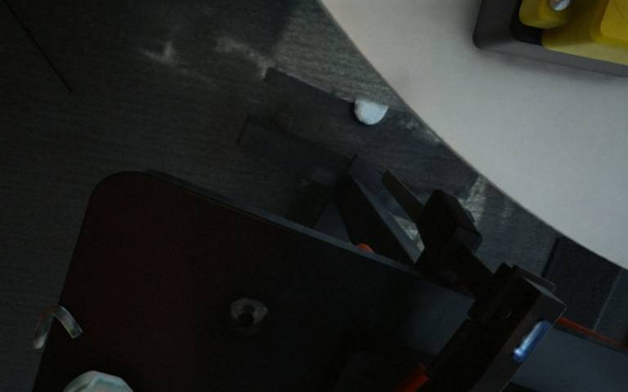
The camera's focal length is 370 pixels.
distance from camera to the washer @ [231, 308]?
(A) 0.196 m (B) 0.113 m
(A)
Where along the depth axis is the surface at [597, 77], counting from the camera?
(A) 0.079 m (B) 0.373 m (C) 0.172 m
(C)
How distant is the washer @ [231, 308] from the surface at [538, 254]?
(A) 0.692 m (B) 1.197 m
(B)
Is the surface at [83, 222] further back in the scene than the surface at [538, 254]?
(A) No (B) Yes
(A)
I'm trying to tell which is farther from the camera, the surface at [563, 124] or the surface at [9, 134].
(A) the surface at [563, 124] (B) the surface at [9, 134]
(B)
